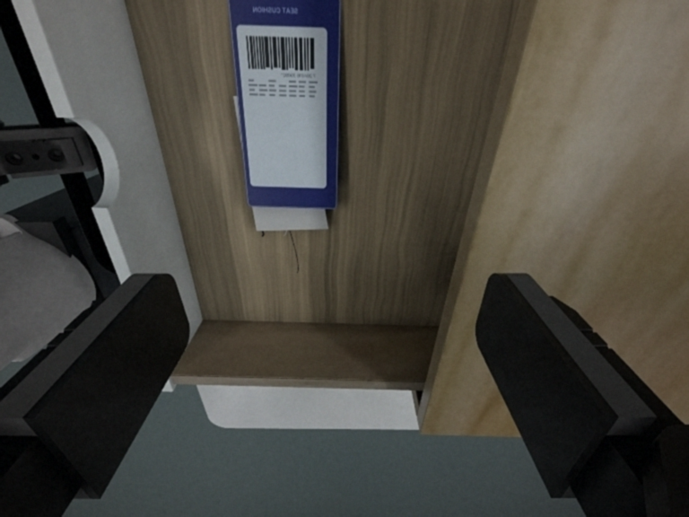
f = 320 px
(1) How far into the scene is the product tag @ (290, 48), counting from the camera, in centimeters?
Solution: The depth is 16.7 cm.
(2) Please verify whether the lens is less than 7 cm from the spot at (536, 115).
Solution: no
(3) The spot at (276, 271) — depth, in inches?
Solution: About 9.6 in from the camera.
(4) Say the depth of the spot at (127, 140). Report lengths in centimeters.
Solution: 16.8 cm from the camera.
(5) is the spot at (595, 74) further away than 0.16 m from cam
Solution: no
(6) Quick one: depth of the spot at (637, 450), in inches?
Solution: I'd say 1.7 in.
